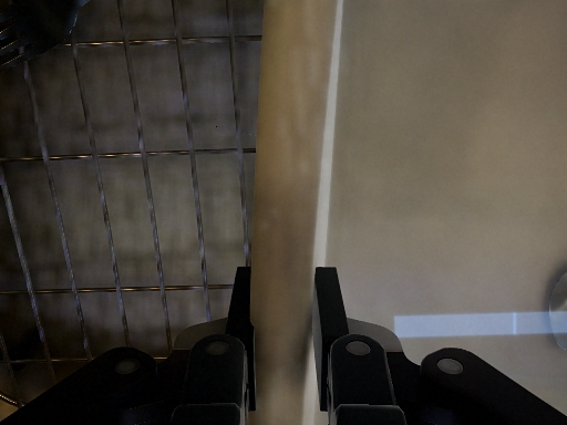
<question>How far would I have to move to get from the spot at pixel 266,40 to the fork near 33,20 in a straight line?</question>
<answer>About 21.3 cm</answer>
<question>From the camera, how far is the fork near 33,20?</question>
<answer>About 26.6 cm</answer>
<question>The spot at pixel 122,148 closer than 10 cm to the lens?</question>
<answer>No</answer>
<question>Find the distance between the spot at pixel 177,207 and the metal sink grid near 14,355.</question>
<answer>About 14.7 cm</answer>
